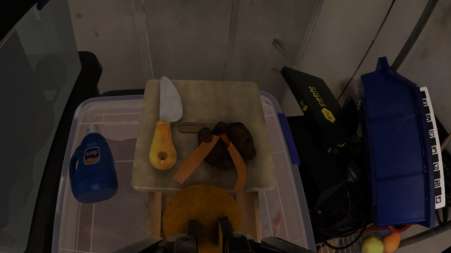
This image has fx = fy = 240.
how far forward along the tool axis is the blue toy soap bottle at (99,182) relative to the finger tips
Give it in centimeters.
11.7 centimeters
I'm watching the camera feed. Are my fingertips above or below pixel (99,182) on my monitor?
Below
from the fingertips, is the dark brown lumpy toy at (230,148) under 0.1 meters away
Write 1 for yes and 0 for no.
1
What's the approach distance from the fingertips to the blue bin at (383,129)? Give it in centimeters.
21.5 centimeters
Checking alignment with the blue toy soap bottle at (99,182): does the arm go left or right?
Left
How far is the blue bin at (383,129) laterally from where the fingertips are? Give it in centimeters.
Right by 36.3 centimeters
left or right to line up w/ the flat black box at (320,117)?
Right
